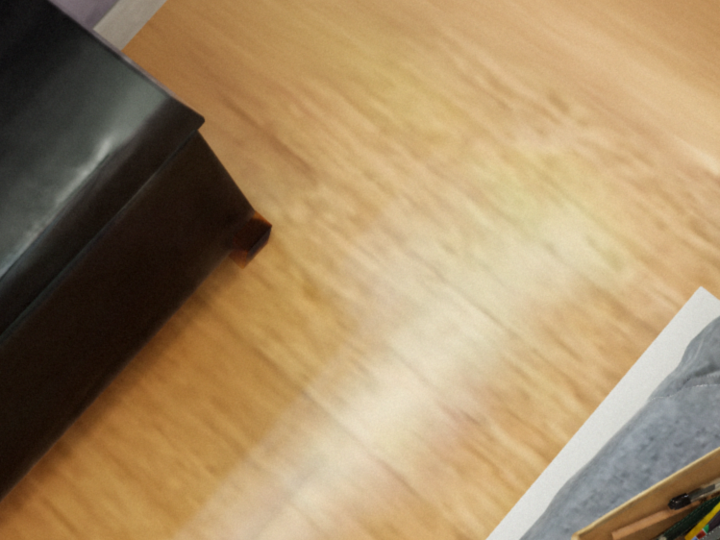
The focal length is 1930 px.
1. How far into the scene is the surface at column 111, row 142, counting from the camera in cm? A rough figure will do. Say it as you would aloud.
two hundred seventy-four centimetres
2. Tell me the distance from the camera to the surface at column 266, row 243. In cm, please. A rough figure will do. Say it as you would aloud.
three hundred ten centimetres
3. Depth to the surface at column 10, row 66, please. In cm, please. A rough figure will do. Say it as you would aloud.
two hundred eighty-five centimetres
4. Estimate the camera's range to the surface at column 158, row 176. In cm, please. A rough figure will do. Say it as you would aloud.
two hundred eighty-one centimetres
5. How far back from the lens is the surface at column 165, row 266 in cm? A rough figure will do. Say it as you would aloud.
two hundred ninety-seven centimetres
